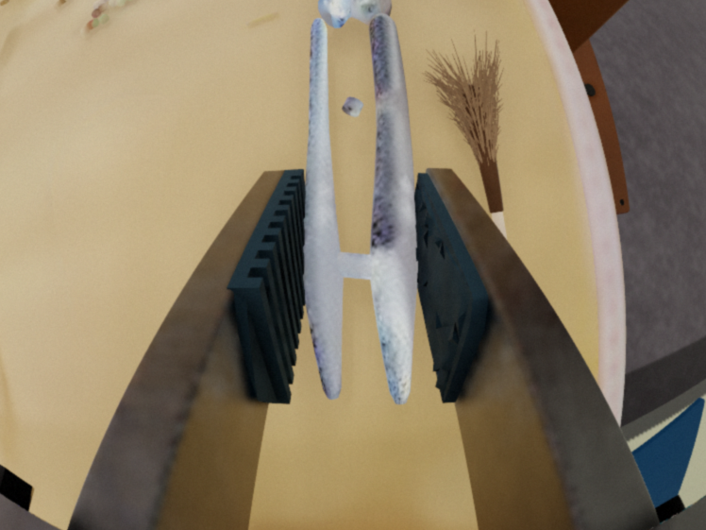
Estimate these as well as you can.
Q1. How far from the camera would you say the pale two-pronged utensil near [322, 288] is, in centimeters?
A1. approx. 7.0 centimeters

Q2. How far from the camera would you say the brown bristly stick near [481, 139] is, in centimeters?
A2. approx. 8.0 centimeters

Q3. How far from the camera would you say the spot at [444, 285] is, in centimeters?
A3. approx. 5.0 centimeters

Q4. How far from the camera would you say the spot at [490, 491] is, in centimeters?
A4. approx. 3.2 centimeters

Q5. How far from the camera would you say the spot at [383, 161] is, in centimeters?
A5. approx. 7.2 centimeters

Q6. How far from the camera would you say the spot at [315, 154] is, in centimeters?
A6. approx. 7.3 centimeters

